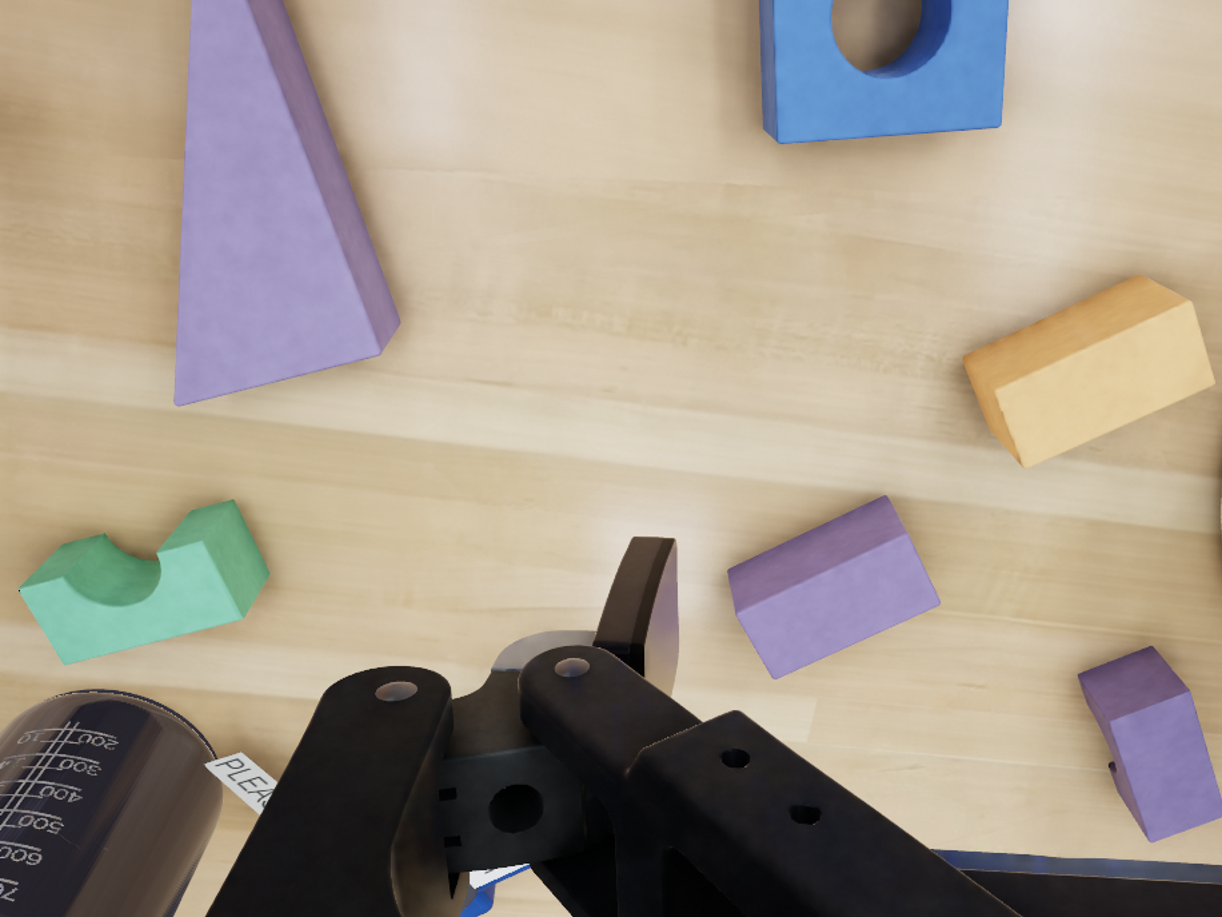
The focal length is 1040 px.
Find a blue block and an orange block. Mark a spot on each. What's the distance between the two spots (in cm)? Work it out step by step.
Blue block: pixel (839, 103), depth ≈ 33.6 cm
Orange block: pixel (1029, 399), depth ≈ 37.8 cm
Gap across the image ≈ 12.0 cm
Depth gap = 37.8 - 33.6 = 4.2 cm
Total distance = √(gap across the image² + depth gap²) = √(12.0² + 4.2²) = 12.7 cm
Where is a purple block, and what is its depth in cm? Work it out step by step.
Location: (849, 570)
Edges: (744, 629), (915, 548)
Span in pixels = √((915 - 744)² + (629 - 548)²) = 189 px
True span ≈ 7.4 cm
Distance = focal length × true span / span in pixels = 1040 × 7.4 / 189 = 40.7 cm
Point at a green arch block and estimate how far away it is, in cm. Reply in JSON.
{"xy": [196, 565], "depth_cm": 38.9}
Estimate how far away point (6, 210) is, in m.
0.369
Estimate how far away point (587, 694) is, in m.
0.109
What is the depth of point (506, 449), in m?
0.417
